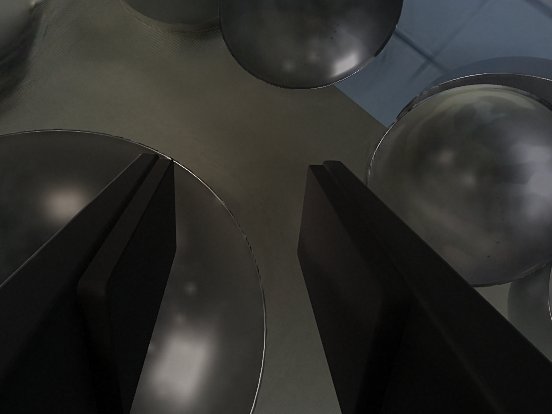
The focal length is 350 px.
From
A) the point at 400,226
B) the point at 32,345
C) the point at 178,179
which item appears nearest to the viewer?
the point at 32,345

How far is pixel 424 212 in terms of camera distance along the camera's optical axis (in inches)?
10.03

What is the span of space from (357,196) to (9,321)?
0.157 ft

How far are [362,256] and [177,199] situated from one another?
0.096 metres

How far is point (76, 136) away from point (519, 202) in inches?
10.02

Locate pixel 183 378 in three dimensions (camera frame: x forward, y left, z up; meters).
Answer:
(0.117, 0.031, -0.057)

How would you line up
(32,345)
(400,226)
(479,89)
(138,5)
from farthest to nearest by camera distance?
1. (138,5)
2. (479,89)
3. (400,226)
4. (32,345)

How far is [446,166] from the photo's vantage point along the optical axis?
252mm

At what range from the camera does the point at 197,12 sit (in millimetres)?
239

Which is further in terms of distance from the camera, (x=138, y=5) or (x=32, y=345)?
(x=138, y=5)

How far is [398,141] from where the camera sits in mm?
233

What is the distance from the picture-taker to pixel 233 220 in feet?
0.385

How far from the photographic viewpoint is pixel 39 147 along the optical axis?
106 millimetres

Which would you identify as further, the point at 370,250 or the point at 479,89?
the point at 479,89

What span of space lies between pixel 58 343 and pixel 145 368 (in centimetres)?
10.5

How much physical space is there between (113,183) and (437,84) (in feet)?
0.648

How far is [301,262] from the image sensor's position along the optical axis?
7.7 centimetres

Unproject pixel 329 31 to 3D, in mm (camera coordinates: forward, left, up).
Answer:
(265, -40, 135)

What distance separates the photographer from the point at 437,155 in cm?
24.9

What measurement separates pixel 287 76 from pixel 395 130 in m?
0.100

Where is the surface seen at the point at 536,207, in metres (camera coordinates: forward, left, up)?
(0.232, -0.156, 0.001)

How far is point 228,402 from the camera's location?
10.5cm

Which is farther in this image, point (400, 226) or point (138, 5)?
point (138, 5)
